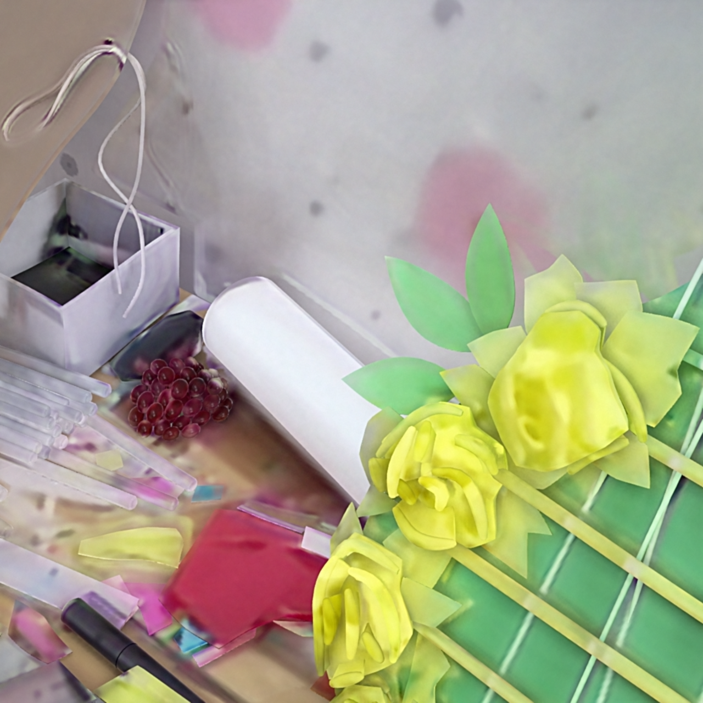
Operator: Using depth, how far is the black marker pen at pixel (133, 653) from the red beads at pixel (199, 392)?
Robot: I get 16.8 centimetres.
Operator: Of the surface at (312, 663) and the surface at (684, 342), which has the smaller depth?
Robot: The surface at (684, 342) is closest.
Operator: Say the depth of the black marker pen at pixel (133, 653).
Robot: I'd say 49.5 centimetres.
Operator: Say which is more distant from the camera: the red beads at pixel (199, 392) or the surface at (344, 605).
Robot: It would be the red beads at pixel (199, 392).
